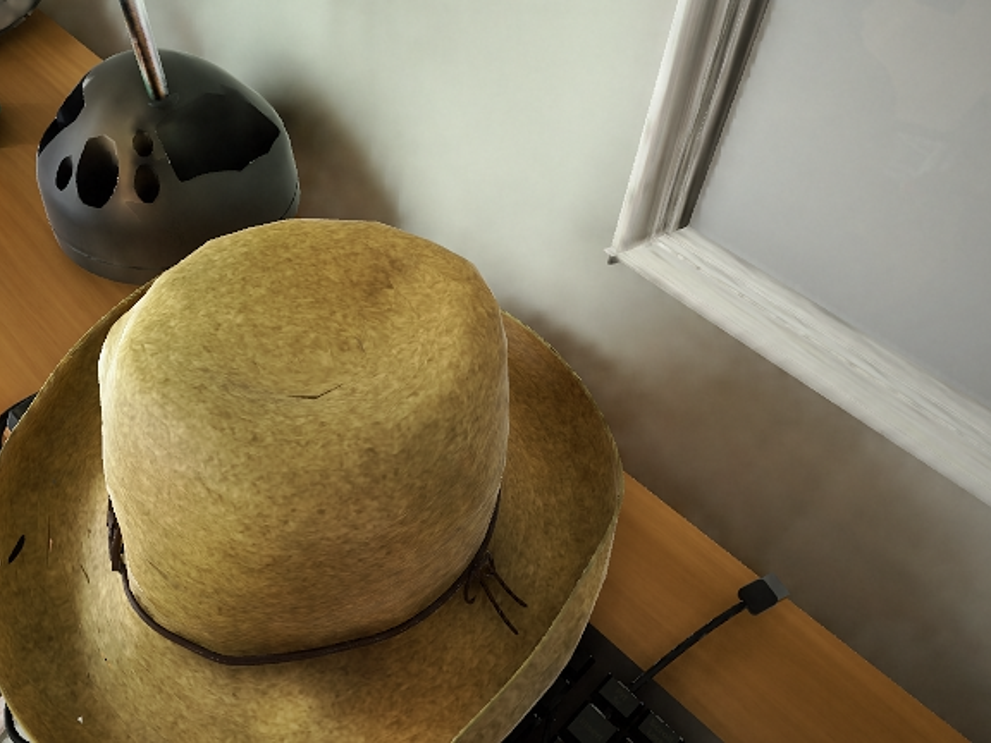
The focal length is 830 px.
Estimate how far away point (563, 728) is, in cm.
32.1
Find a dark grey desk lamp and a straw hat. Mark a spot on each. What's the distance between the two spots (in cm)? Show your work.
Dark grey desk lamp: at (202, 160), depth: about 51.1 cm
Straw hat: at (272, 446), depth: about 26.2 cm
Difference across the image: about 17.6 cm
Depth difference = 51.1 - 26.2 = 24.9 cm
Distance = sqrt(difference across the image^2 + depth difference^2) = sqrt(17.6^2 + 24.9^2) = 30.5 cm
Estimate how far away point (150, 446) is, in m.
0.27
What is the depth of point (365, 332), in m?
0.32
